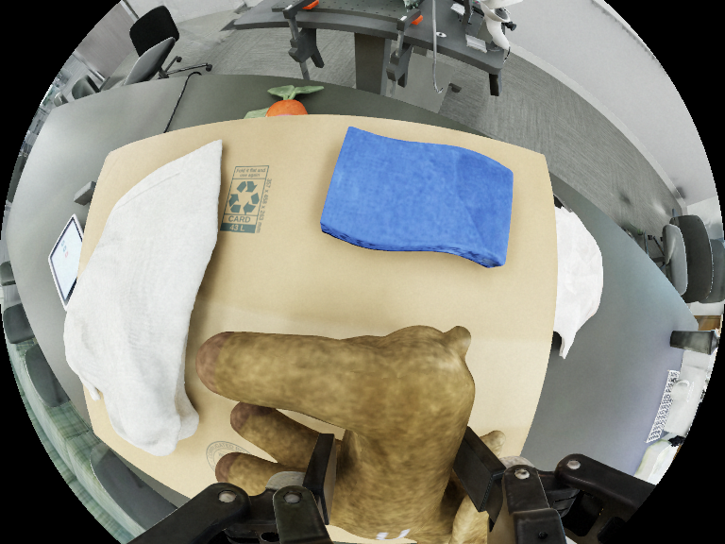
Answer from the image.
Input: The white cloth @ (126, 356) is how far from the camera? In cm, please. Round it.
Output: 10 centimeters
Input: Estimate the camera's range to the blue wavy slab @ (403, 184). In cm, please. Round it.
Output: 13 centimeters
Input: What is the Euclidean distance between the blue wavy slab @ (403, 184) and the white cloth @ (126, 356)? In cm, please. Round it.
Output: 20 centimeters
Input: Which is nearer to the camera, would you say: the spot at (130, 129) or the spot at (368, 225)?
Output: the spot at (368, 225)
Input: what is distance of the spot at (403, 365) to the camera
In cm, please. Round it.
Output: 8 centimeters
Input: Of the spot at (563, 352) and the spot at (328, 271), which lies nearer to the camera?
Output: the spot at (328, 271)
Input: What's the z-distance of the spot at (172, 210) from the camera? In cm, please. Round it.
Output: 14 centimeters
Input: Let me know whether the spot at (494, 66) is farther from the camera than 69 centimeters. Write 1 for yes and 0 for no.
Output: 0
